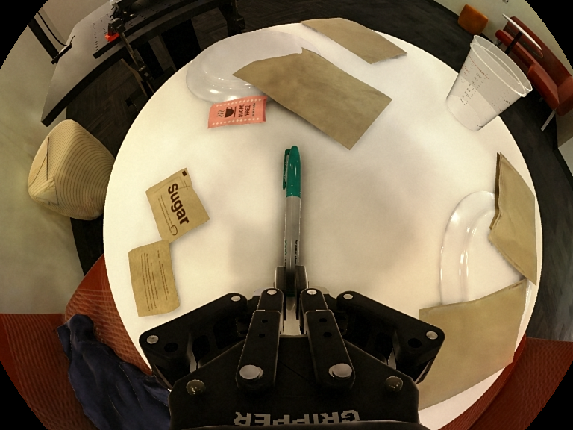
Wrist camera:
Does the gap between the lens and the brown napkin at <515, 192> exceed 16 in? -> no
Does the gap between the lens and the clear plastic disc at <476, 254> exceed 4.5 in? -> yes
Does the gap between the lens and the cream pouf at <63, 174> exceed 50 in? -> no
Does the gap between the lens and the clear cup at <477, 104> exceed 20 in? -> no
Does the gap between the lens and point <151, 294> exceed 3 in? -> yes
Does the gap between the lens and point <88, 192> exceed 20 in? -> yes
